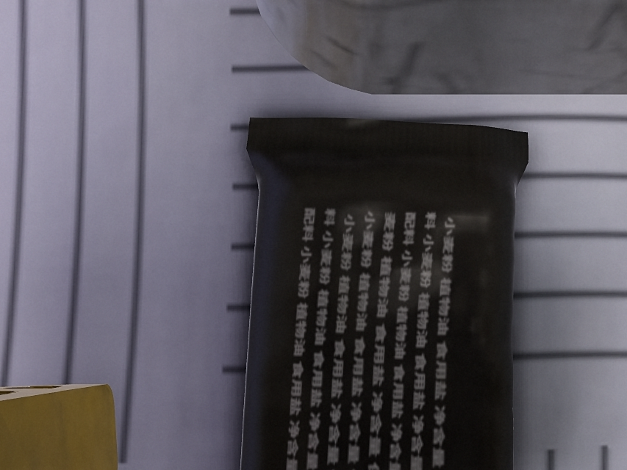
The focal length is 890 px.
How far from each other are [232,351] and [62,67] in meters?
0.072

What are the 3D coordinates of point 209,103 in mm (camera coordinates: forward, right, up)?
(194, -23, 29)

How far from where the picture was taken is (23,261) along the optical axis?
191 millimetres

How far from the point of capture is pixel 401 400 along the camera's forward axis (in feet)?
0.568

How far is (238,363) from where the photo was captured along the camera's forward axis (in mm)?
188

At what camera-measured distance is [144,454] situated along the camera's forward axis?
0.186 meters

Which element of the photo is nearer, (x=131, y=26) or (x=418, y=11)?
(x=418, y=11)

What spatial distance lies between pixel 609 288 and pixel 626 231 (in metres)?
0.013

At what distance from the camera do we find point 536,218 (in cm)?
19.4

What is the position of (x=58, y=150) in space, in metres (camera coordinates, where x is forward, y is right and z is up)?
(0.193, -0.055, 0.018)

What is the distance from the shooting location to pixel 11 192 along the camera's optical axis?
0.192 meters

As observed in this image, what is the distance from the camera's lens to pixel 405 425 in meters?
0.172

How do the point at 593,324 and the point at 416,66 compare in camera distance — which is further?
the point at 593,324

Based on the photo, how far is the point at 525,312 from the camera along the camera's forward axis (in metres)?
0.191

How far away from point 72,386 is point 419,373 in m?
0.083
